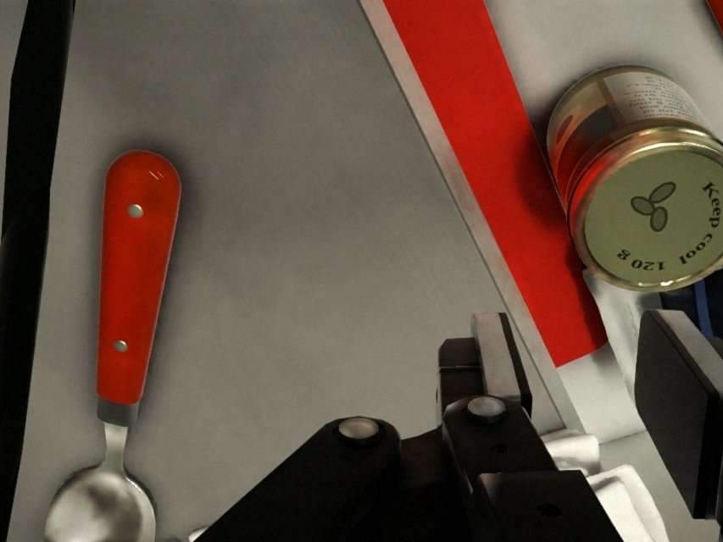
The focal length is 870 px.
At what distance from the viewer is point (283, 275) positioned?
27.1 cm

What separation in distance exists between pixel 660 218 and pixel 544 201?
0.307ft

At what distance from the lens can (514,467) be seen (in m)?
0.110

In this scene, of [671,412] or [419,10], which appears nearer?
[671,412]

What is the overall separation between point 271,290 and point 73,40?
93 mm

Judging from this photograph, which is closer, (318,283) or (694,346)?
(694,346)

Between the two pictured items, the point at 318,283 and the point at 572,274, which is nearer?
the point at 318,283

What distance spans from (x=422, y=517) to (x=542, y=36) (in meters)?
0.334

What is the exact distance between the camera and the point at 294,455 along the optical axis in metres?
0.115

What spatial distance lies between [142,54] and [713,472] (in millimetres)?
175

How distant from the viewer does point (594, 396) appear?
1.735 ft

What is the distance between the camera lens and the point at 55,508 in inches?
12.76

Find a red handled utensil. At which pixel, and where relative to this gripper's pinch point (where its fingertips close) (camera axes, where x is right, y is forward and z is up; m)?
(113, 511), offset (-0.134, 0.161, -0.074)

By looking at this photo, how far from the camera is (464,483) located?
0.357 feet

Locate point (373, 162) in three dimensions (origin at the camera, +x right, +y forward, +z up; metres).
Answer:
(0.003, 0.248, 0.031)

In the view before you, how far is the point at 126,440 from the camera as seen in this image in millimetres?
313

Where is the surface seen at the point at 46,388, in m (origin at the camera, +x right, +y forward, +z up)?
(-0.109, 0.301, -0.041)

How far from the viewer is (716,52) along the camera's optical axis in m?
0.410
